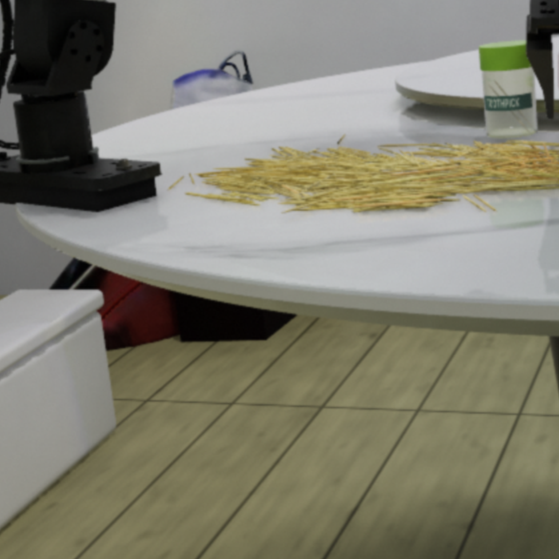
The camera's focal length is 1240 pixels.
<question>I'm trying to figure out if point (x=428, y=168) or point (x=295, y=483) is closer to the camera. Which?</question>
<answer>Point (x=428, y=168)</answer>
<question>Between point (x=383, y=371) and the clear jar at (x=514, y=88), which is nearer the lens?</question>
<answer>The clear jar at (x=514, y=88)</answer>
<question>depth from camera for point (x=130, y=516)</question>
<answer>2.21 meters</answer>
<question>Between point (x=46, y=547) and point (x=263, y=447), which is further from where the shot was taken?</question>
<answer>Point (x=263, y=447)</answer>
<question>How far is point (x=82, y=303) from me, looking through this camera?</question>
<answer>2.46 meters</answer>
<question>what's the real distance point (x=263, y=447) to point (x=383, y=371)</question>
<answer>0.46 meters</answer>
<question>How far does the clear jar at (x=514, y=88) sit from point (x=295, y=483)?</question>
<answer>1.30 meters</answer>
